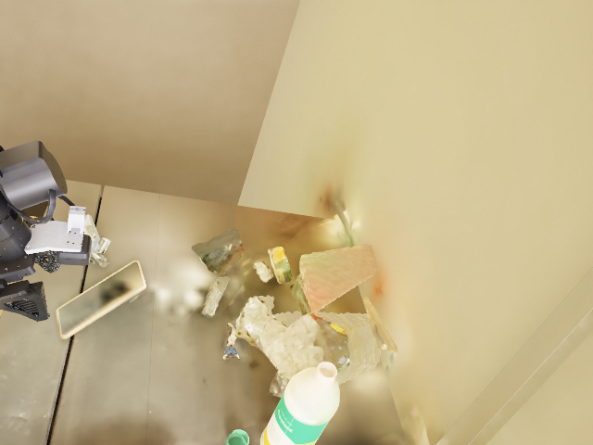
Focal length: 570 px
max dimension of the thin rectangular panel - 0.23 m
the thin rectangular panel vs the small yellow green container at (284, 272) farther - the small yellow green container
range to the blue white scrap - 1.27 m
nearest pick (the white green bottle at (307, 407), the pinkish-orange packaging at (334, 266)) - the white green bottle
